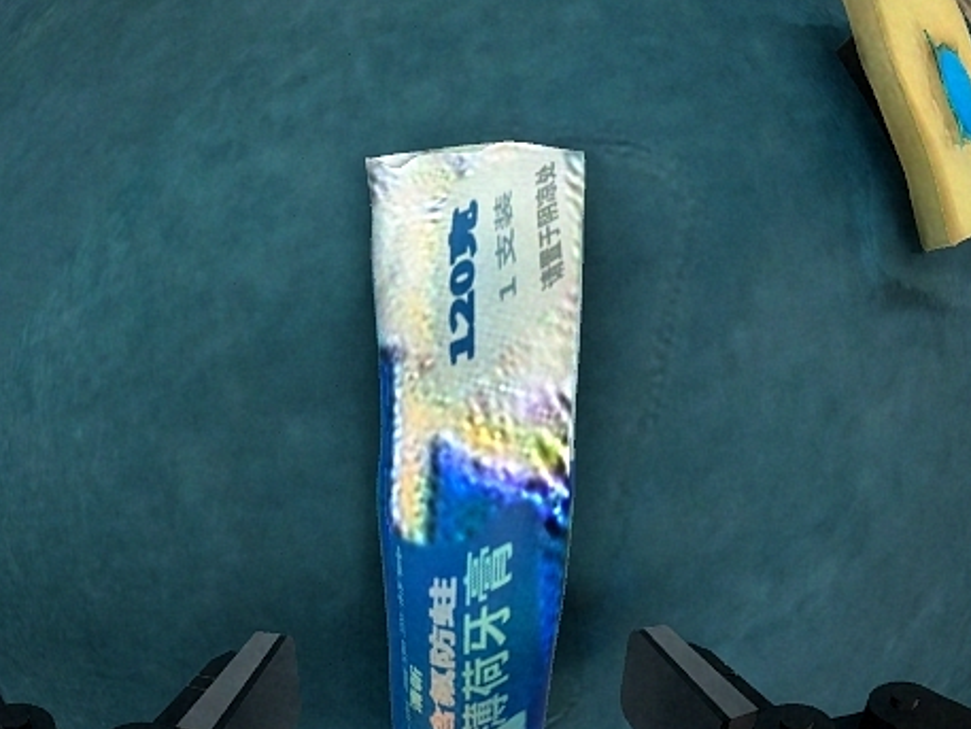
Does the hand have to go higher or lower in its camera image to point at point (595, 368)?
up
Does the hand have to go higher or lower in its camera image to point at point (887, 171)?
up
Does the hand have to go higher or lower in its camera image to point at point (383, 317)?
up
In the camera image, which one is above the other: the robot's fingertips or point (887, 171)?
point (887, 171)
